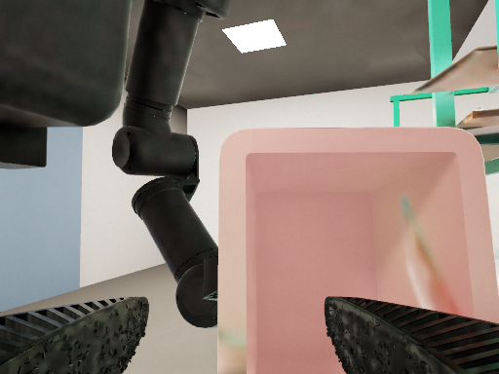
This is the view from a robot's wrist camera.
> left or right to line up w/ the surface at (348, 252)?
right
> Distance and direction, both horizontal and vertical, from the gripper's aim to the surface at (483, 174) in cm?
10.0 cm to the right, 4.6 cm up
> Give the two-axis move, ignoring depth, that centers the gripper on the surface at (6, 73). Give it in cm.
15.7 cm to the left, 11.7 cm up
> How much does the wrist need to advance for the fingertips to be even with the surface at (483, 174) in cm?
approximately 2.8 cm
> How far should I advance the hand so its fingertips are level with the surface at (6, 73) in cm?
approximately 10.8 cm
